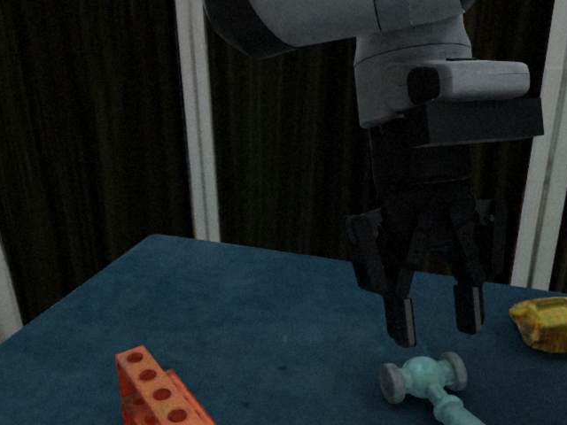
Compute the norm of the vector from pixel (452, 207) to the light blue toy hammer at (428, 371).
Options: 34.3 cm | 16.4 cm | 7.8 cm
16.4 cm
Does the light blue toy hammer at (428, 371) lie farther from the camera than pixel (526, 319)?
Options: No | Yes
No
Is it the case that pixel (462, 207) lies farther from the camera than pixel (371, 29)?
Options: No | Yes
Yes
Which one is closer up, pixel (452, 207) or pixel (566, 341)?
Options: pixel (566, 341) | pixel (452, 207)
pixel (452, 207)
For my depth test, please say which of pixel (421, 62) and pixel (387, 375) is the farther object.
Options: pixel (421, 62) | pixel (387, 375)
pixel (387, 375)
How far is it from pixel (526, 319) over to pixel (566, 341)?
Options: 4.5 cm | 2.4 cm
4.5 cm
